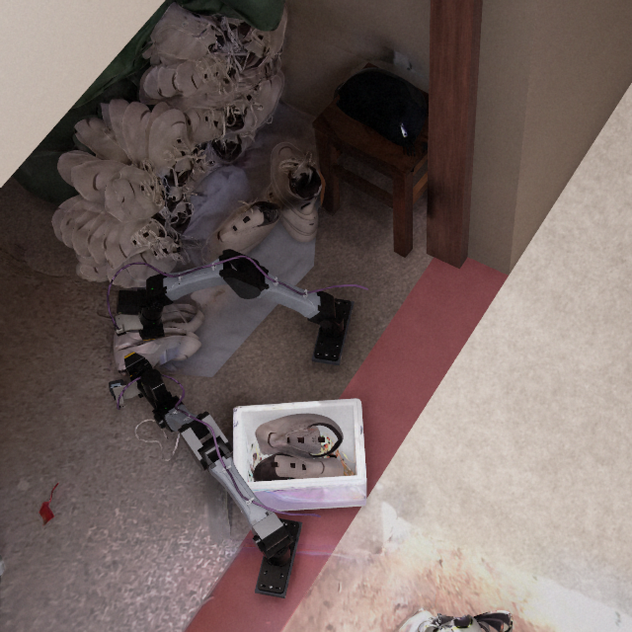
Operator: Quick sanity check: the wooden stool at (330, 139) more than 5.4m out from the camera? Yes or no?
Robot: no
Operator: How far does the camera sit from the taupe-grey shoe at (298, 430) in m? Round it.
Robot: From the look of it, the taupe-grey shoe at (298, 430) is 3.8m from the camera.
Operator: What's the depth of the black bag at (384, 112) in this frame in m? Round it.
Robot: The range from the camera to the black bag at (384, 112) is 4.0m.
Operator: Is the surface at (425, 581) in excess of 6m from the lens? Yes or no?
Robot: no
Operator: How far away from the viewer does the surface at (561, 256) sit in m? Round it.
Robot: Along the camera's viewing axis, the surface at (561, 256) is 4.3m out.
